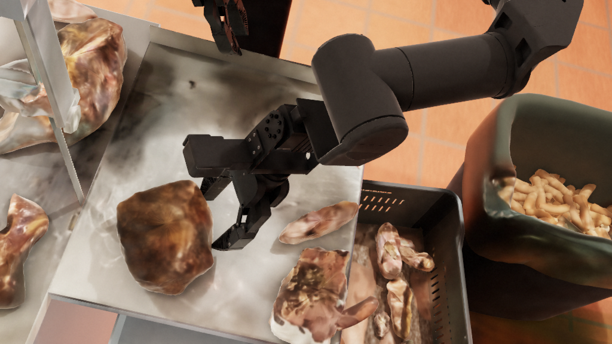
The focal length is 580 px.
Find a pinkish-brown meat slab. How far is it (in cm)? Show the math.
Position in the image: (305, 297)
Edge pixels: (270, 328), (345, 276)
Size in the image = sqrt((345 - 270)**2 + (328 - 276)**2) = 91 px
Physical size ~ 13.3 cm
Depth = focal length * physical size / size in the image = 580 * 13.3 / 91 = 84.8 cm
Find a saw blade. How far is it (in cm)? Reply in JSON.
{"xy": [63, 148], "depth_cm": 72.7}
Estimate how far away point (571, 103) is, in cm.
150.3
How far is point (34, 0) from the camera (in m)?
0.47
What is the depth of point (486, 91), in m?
0.67
